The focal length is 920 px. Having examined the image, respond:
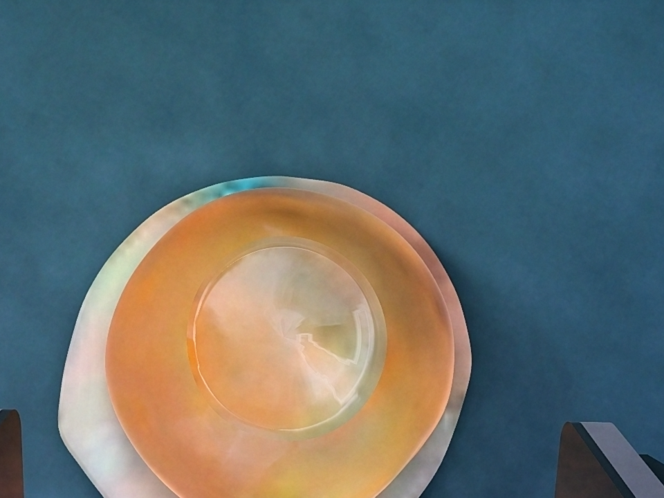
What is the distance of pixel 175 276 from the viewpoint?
16.8 cm

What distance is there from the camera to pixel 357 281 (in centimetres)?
16.5

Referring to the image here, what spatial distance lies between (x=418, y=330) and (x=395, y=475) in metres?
0.03

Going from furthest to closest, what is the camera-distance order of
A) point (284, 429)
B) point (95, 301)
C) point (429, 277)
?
1. point (95, 301)
2. point (429, 277)
3. point (284, 429)

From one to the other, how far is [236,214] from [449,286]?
0.07 metres

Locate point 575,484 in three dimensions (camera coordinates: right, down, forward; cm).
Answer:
(3.7, 3.6, 13.9)

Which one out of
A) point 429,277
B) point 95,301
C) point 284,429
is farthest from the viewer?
point 95,301

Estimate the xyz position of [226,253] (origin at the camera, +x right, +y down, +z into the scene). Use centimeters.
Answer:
(-1.9, 0.1, 16.6)

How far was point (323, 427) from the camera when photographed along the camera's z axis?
6.31 inches

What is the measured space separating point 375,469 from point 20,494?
2.47 inches

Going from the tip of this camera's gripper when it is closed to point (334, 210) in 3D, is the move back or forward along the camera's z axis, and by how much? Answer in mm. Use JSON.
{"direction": "forward", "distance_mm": 28}

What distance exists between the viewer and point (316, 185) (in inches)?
8.70

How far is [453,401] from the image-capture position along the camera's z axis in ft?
0.70

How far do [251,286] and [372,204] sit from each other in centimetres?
6.3

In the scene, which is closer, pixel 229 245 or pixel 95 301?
pixel 229 245

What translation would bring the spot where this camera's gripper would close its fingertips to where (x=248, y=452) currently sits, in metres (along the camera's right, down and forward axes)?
(-0.008, 0.002, 0.010)

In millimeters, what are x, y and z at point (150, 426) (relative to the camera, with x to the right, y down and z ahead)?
(-34, 33, 170)

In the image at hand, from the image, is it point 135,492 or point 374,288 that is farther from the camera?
point 135,492

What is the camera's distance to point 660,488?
122 mm

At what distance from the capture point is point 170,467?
173 millimetres

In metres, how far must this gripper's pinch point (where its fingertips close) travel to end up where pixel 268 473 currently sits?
0.01

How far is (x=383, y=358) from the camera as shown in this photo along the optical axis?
0.536 feet

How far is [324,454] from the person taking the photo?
0.533 feet

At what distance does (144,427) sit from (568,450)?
7.7cm

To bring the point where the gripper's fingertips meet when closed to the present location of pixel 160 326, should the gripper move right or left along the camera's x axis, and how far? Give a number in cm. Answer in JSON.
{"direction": "left", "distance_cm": 2.5}

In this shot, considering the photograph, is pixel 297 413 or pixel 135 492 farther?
pixel 135 492

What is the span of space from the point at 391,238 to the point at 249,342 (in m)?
0.04
